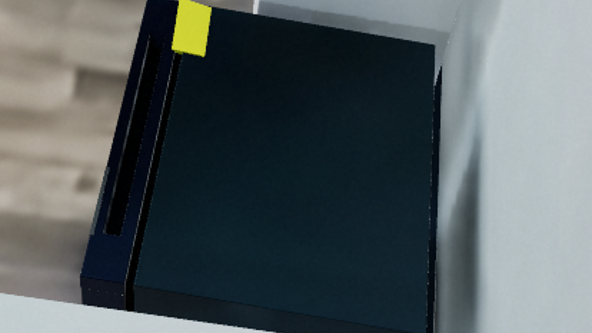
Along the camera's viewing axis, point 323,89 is 6.2 feet out.
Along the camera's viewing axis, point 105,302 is 5.7 feet out.
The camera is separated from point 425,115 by 6.2 feet.
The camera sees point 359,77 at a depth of 6.2 feet.
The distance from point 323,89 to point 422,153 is 0.5 feet.
